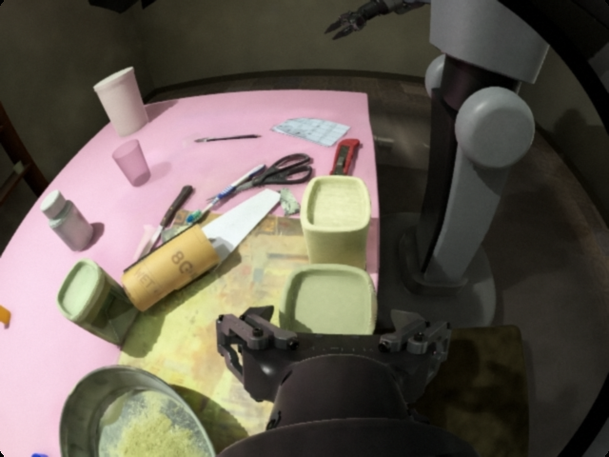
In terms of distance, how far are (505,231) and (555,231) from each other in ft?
1.698

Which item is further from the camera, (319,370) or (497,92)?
(497,92)

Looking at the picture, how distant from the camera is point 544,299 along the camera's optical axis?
0.919 meters

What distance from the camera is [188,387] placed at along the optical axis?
0.243 m

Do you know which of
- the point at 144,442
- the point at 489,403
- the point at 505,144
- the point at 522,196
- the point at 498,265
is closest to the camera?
the point at 144,442

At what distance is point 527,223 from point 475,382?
1.367 metres

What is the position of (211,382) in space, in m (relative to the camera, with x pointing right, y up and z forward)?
(-0.106, -0.176, 0.249)

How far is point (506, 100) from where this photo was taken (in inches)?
10.12

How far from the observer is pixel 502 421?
1.176 feet

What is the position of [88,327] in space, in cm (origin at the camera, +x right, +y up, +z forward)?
(-25.5, -11.7, 21.7)

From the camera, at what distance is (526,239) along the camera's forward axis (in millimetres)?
1164

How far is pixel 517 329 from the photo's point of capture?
49.7 centimetres

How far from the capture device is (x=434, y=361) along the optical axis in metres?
0.128

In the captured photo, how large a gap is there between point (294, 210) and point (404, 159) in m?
1.477

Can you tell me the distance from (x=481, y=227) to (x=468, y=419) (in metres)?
0.443

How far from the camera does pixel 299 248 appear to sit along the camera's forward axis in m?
0.363

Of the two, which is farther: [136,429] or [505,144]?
[505,144]
